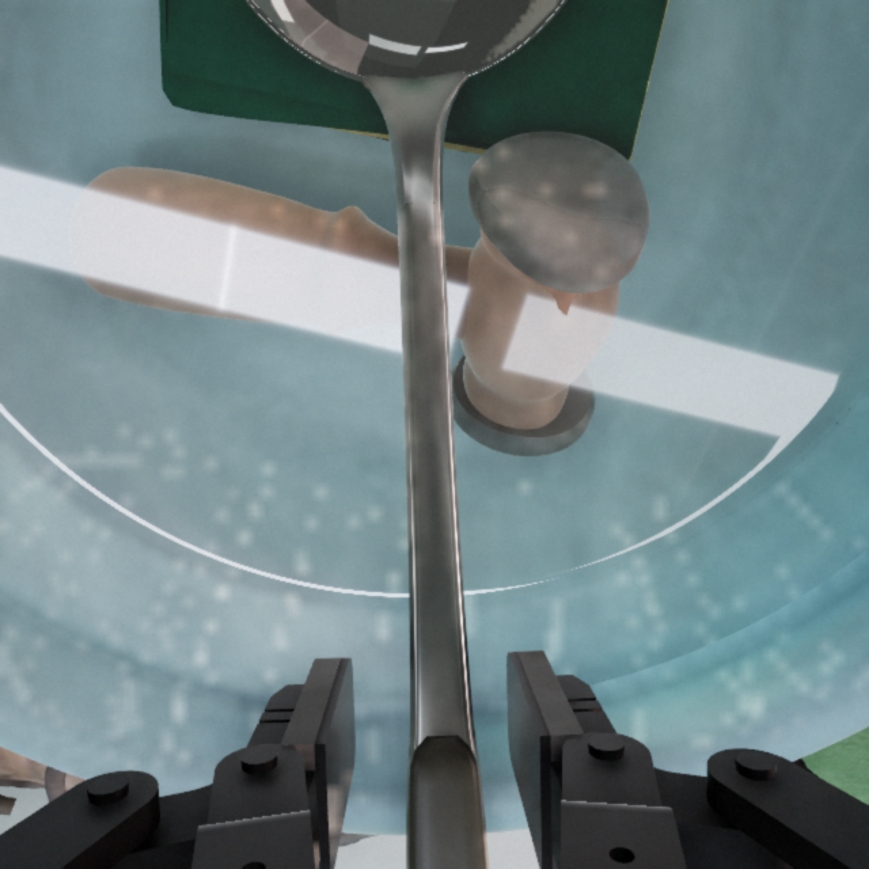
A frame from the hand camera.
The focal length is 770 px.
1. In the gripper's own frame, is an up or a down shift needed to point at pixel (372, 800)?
down
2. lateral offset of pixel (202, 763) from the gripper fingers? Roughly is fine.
left by 5 cm
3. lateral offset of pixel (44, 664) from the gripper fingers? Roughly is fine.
left by 7 cm
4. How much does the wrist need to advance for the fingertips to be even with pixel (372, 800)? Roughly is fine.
roughly 1 cm
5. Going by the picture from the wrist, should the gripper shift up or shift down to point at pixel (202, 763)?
down
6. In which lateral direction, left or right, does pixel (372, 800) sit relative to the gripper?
left
